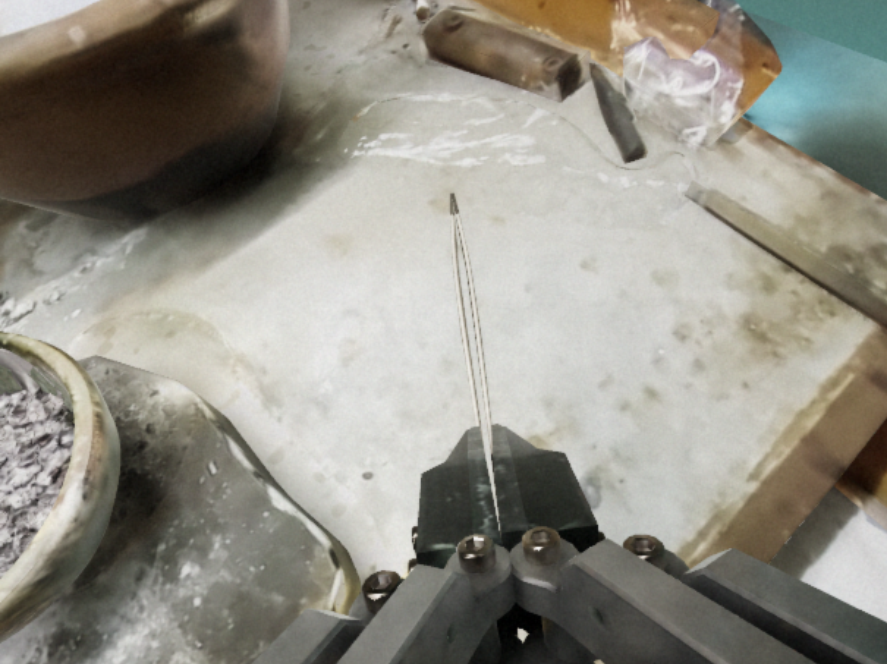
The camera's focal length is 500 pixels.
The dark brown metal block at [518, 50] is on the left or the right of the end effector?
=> right
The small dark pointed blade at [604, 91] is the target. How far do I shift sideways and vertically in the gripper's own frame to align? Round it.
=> right 8 centimeters and up 13 centimeters
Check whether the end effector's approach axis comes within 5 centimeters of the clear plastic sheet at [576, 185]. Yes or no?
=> no
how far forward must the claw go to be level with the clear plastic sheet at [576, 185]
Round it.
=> 14 centimeters
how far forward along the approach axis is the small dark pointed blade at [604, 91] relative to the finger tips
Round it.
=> 19 centimeters
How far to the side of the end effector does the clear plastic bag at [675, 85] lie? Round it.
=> right 11 centimeters
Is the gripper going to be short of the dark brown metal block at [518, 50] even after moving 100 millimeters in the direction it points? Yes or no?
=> yes
